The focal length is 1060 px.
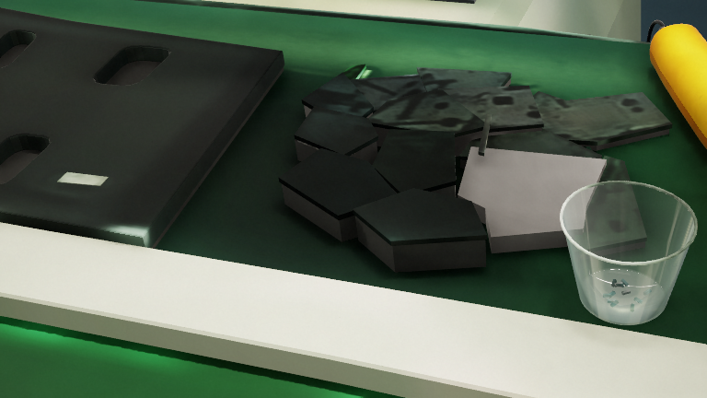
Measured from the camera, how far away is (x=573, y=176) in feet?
1.96

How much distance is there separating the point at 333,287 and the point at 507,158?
0.14 m

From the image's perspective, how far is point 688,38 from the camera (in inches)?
26.23

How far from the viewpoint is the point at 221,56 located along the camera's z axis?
74.5cm

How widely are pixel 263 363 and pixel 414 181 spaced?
0.457 ft

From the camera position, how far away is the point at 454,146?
2.030 ft

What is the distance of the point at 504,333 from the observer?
0.51 metres

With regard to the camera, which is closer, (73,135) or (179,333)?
(179,333)

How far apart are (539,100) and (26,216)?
322 mm

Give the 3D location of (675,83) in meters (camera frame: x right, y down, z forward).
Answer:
(0.196, -0.071, 0.646)

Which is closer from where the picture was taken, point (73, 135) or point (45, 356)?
point (45, 356)

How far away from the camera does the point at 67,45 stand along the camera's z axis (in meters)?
0.78

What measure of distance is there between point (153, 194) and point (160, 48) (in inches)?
7.28

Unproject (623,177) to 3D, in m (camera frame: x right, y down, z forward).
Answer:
(0.153, -0.012, 0.598)

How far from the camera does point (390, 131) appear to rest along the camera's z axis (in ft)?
2.09

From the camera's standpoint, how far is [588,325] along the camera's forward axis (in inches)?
19.88

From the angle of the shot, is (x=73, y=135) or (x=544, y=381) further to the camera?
(x=73, y=135)
